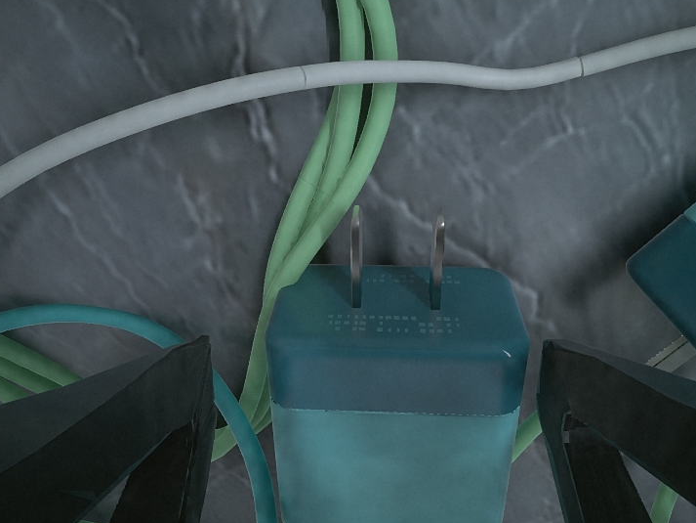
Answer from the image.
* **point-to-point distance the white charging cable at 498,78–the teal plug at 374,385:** 0.051 meters
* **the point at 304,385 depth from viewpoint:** 0.094 meters
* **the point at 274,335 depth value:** 0.093 meters
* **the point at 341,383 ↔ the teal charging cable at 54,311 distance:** 0.060 meters
